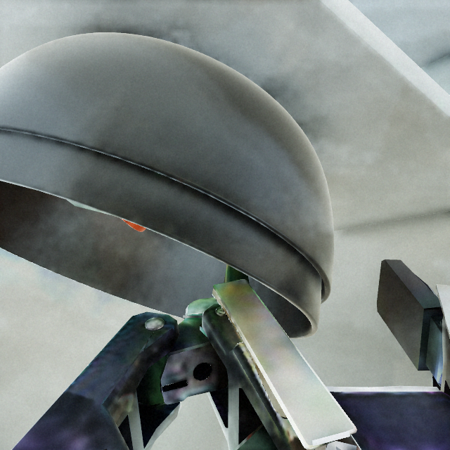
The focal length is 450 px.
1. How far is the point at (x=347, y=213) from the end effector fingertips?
102 millimeters.
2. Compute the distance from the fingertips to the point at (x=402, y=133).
69 millimeters.
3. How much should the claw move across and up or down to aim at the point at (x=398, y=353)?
48 millimeters to the right; 51 millimeters down.
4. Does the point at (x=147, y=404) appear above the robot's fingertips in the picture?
No.
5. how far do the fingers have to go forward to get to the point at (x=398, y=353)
29 millimeters.
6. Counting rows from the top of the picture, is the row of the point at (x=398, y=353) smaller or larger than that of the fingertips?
Larger.
